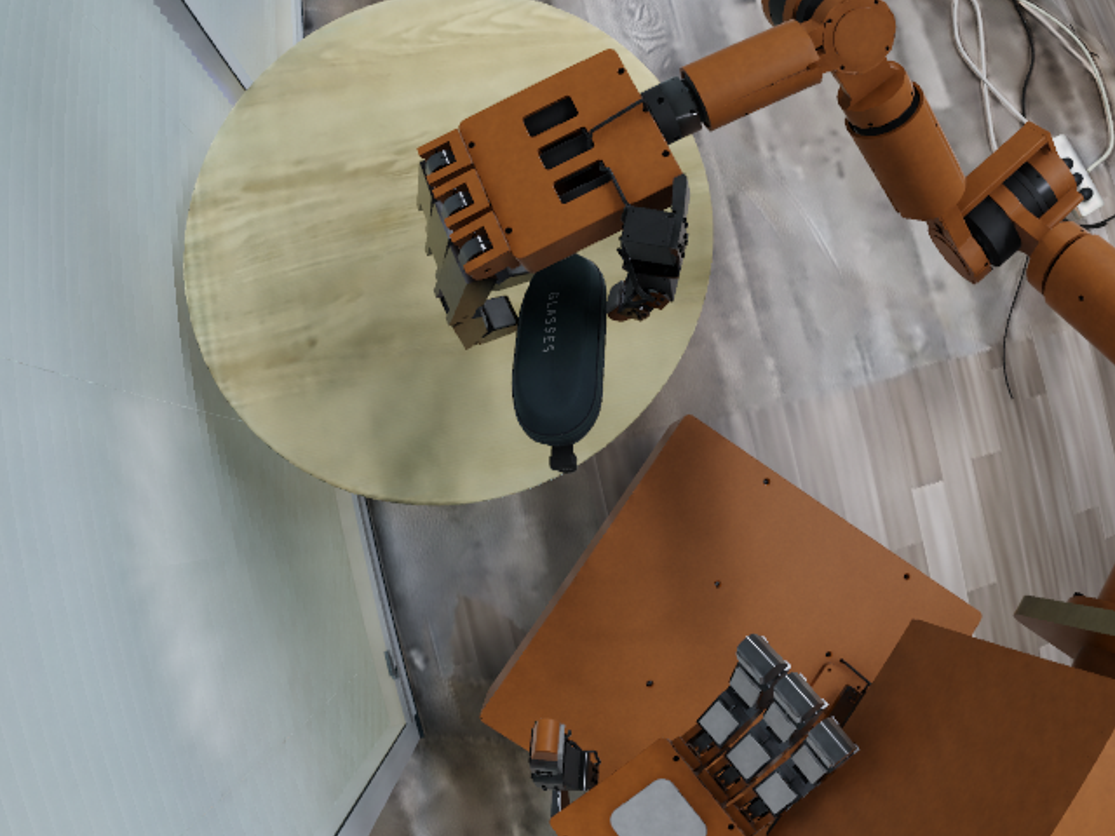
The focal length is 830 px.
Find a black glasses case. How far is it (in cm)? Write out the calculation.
Location: (561, 293)
Endpoints: (514, 360), (604, 365)
Span in pixels = √((604 − 514)² + (365 − 360)²) = 90 px
Real span ≈ 6.9 cm
Depth = focal length × real span ÷ span in pixels = 830 × 6.9 ÷ 90 = 63.6 cm
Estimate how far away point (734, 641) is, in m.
1.24
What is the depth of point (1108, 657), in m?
0.44
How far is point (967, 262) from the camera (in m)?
0.74
